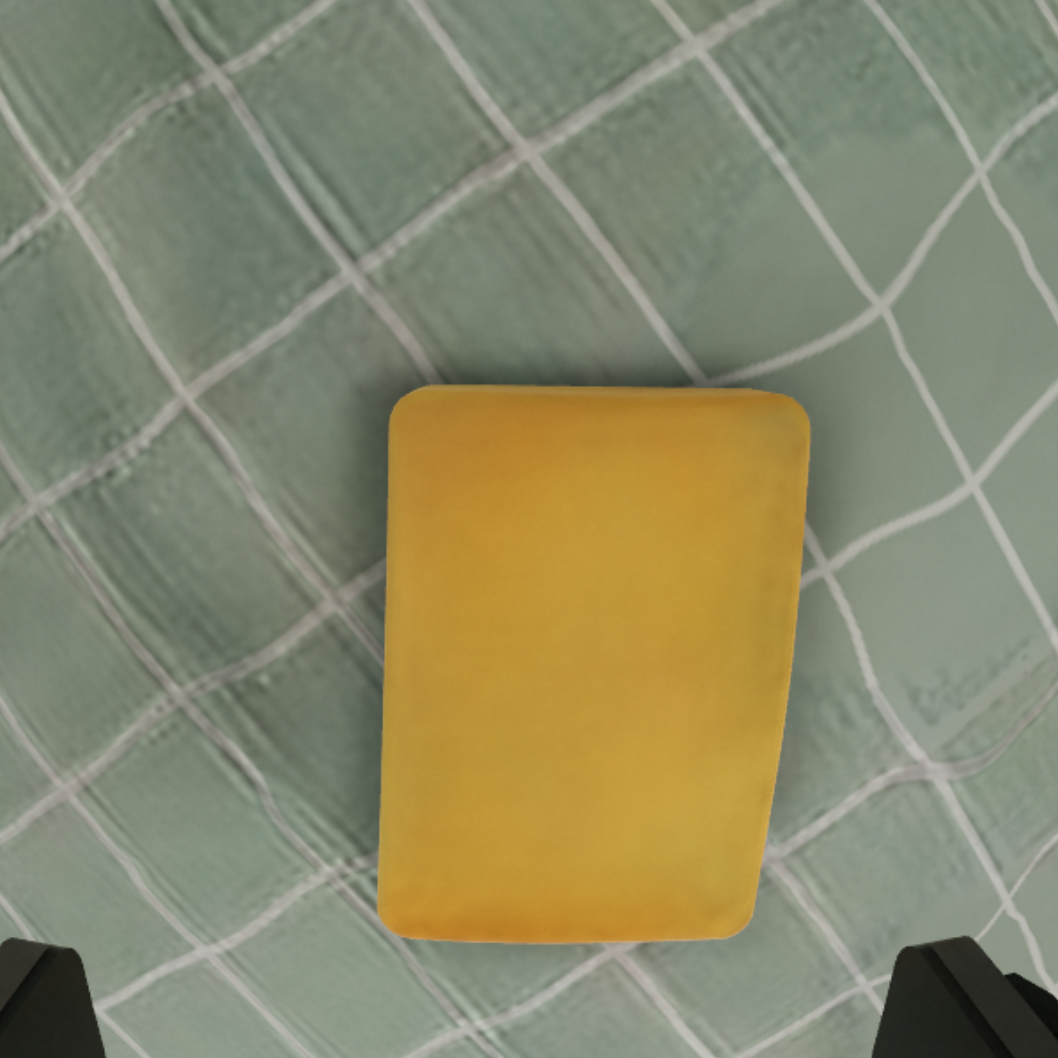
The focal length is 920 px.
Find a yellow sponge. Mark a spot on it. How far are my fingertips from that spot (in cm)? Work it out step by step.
Where the fingertips would meet: at (490, 1010), depth ≈ 8.6 cm
Yellow sponge: at (651, 621), depth ≈ 13.6 cm
Forward = object depth - fingertip depth = 13.6 - 8.6 = 5.0 cm
Right of the fingertips ≈ 2.5 cm
Down from the fingertips ≈ -3.4 cm
Straight-line distance = sqrt(forward^2 + right^2 + down^2) = sqrt(5.0^2 + 2.5^2 + (-3.4)^2) = 6.5 cm
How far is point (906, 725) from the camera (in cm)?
16.9
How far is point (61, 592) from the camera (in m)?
0.162
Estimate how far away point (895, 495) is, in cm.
16.5
